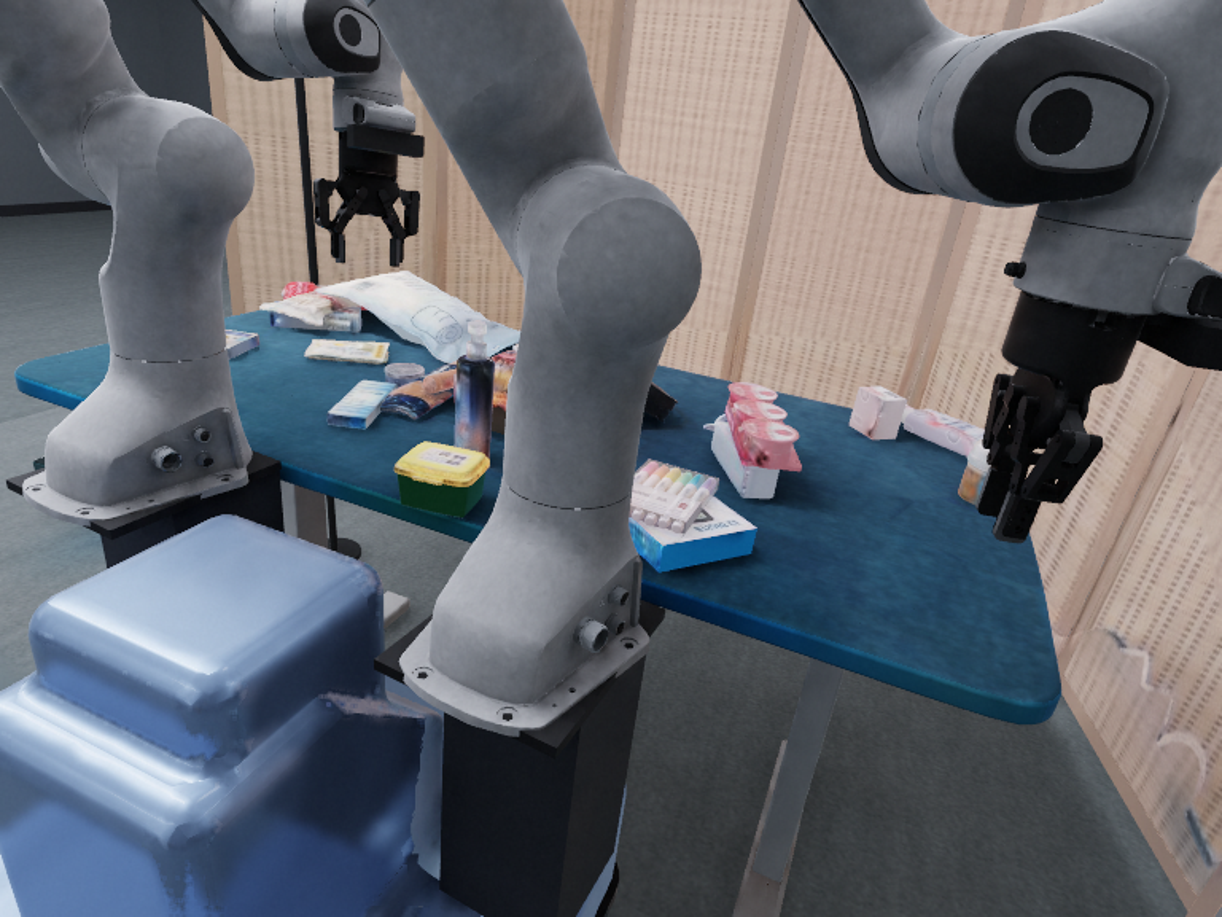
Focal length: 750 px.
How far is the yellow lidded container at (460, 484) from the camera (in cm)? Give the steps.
Physical span ≈ 10.0 cm
Edge pixels: (394, 469), (483, 487)
Apparent span = √((483 − 394)² + (487 − 469)²) = 91 px
Depth = focal length × physical span / apparent span = 750 × 10.0 / 91 = 82.4 cm
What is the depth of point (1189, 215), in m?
0.442
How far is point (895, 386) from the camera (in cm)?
188.3
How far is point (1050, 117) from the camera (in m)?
0.401
